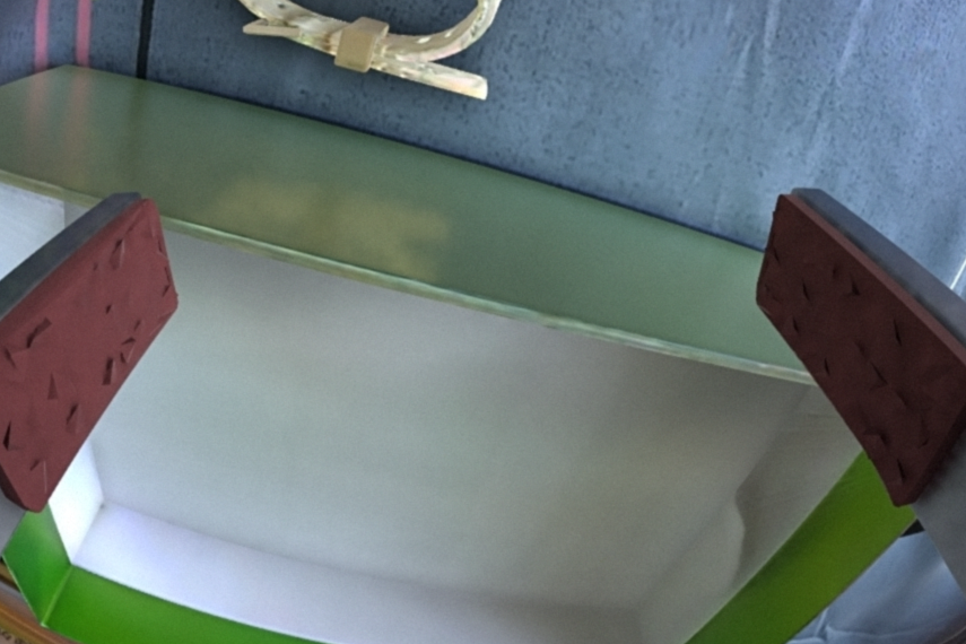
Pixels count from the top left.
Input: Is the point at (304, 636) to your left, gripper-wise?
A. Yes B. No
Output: A.
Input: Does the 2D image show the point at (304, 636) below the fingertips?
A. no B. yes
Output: B.
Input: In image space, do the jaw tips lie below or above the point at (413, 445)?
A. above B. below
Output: A.
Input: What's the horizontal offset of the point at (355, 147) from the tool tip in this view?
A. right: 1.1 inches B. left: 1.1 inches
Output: B.
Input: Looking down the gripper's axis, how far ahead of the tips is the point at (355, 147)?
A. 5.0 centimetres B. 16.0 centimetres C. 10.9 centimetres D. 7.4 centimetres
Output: D.
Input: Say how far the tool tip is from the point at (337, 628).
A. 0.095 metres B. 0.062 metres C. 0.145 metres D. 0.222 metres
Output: D.
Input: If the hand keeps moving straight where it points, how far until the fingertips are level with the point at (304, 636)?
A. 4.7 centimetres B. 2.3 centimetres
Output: A.
